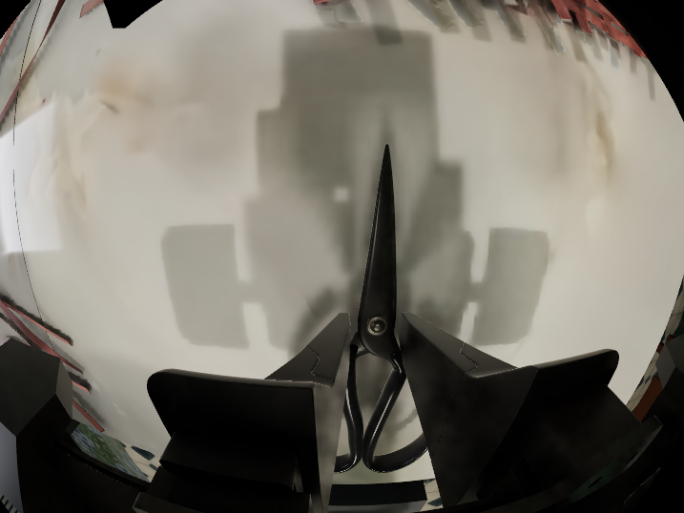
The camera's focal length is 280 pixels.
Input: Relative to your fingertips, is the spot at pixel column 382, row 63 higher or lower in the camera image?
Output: The spot at pixel column 382, row 63 is higher in the camera image.
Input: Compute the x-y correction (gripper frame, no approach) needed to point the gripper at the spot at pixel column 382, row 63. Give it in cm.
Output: The sideways and vertical offset from the gripper's axis to the spot at pixel column 382, row 63 is 0.5 cm right and 10.7 cm up.
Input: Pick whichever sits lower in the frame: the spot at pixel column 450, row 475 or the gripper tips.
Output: In the frame, the spot at pixel column 450, row 475 appears lower than the gripper tips.
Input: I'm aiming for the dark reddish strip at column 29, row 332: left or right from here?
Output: With respect to the fingers, the dark reddish strip at column 29, row 332 is located on the left.
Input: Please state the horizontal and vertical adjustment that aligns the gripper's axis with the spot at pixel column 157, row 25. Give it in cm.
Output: The in-plane displacement from the gripper axis to the spot at pixel column 157, row 25 amounts to 10.3 cm left and 14.6 cm up.
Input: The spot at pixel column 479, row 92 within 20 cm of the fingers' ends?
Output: yes
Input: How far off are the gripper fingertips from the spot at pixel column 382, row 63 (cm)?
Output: The spot at pixel column 382, row 63 is located 10.9 cm from the end effector's fingertips.
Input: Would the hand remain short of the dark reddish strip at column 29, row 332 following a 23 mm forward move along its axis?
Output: no
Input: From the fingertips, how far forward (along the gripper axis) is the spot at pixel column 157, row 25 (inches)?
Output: In the gripper's forward direction, the gap from the tips to the spot at pixel column 157, row 25 measures 0.8 in.
